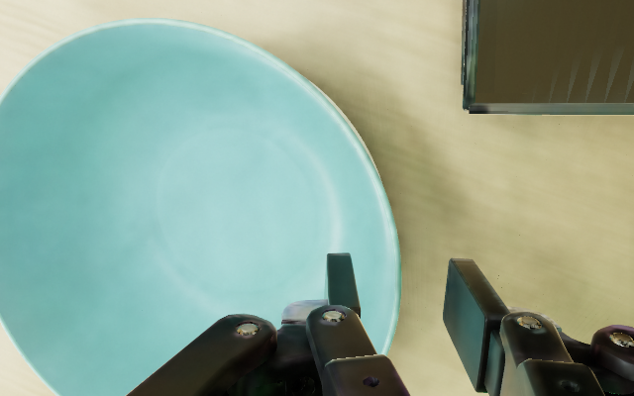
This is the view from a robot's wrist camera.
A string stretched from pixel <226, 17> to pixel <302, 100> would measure 2.1in.
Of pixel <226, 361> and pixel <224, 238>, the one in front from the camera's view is pixel <226, 361>.
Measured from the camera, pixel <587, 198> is 9.1in away.
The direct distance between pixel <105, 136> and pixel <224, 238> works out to 2.8in.
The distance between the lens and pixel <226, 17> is 9.7in.
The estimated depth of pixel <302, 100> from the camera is 9.0in.
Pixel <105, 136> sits 10.1in from the camera.
